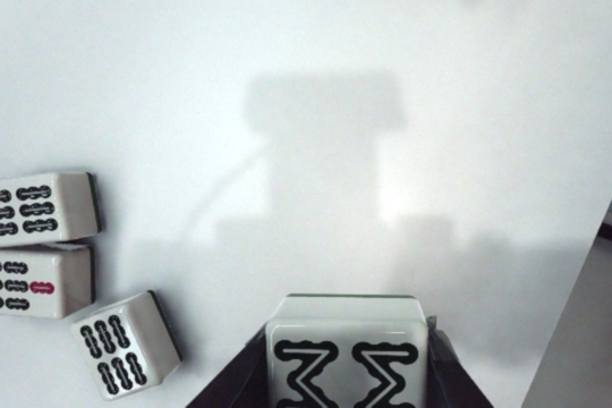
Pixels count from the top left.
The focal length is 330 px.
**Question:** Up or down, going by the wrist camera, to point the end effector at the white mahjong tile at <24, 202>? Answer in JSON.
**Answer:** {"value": "up"}

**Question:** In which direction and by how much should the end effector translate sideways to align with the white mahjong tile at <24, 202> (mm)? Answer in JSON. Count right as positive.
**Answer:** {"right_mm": -157}

